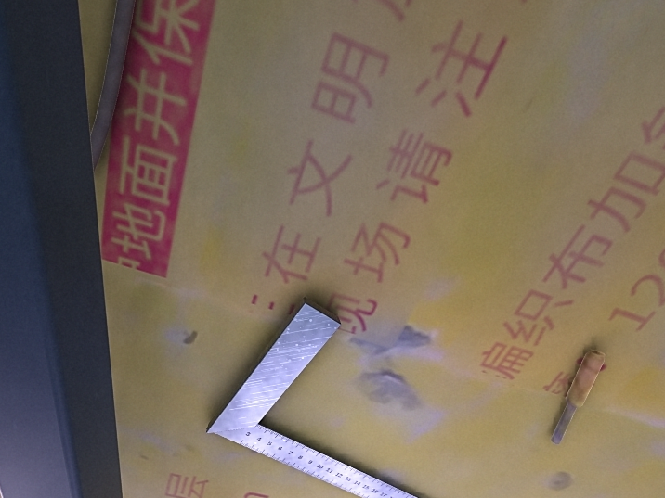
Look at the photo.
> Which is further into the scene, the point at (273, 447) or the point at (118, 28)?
The point at (273, 447)
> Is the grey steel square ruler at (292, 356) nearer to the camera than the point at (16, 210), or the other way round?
The point at (16, 210)
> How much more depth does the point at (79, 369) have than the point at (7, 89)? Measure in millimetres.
Around 23 millimetres
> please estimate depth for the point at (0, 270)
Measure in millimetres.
Around 62 millimetres
